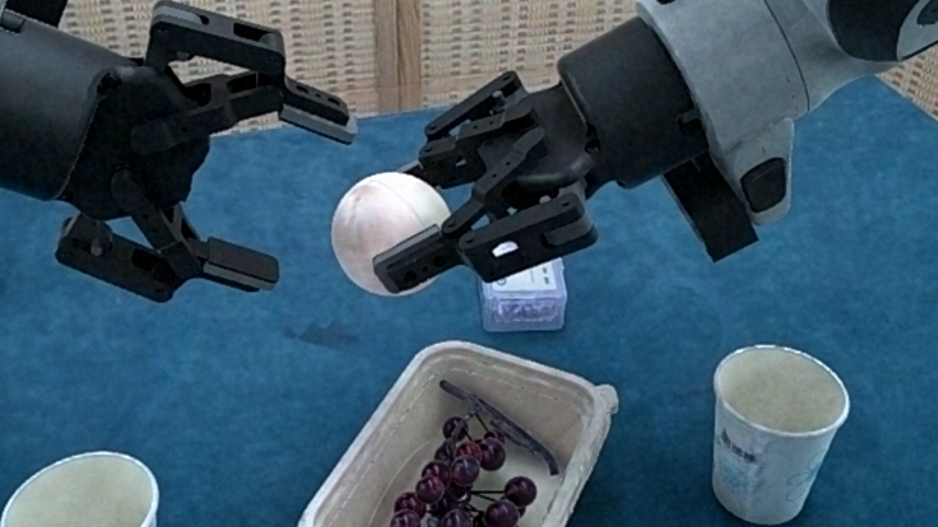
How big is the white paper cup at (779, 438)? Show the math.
Real size ≈ 10.1 cm
Edge pixels: (779, 523), (781, 347)
Apparent size = √((781 − 779)² + (523 − 347)²) = 176 px
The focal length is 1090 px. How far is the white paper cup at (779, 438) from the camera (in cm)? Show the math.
Depth = focal length × real size / apparent size = 1090 × 10.1 / 176 = 62.6 cm
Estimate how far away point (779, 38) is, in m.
0.488
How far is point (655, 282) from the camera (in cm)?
82.3
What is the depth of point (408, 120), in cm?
102.8
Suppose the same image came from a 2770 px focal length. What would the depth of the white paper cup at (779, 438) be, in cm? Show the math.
Depth = focal length × real size / apparent size = 2770 × 10.1 / 176 = 159.0 cm
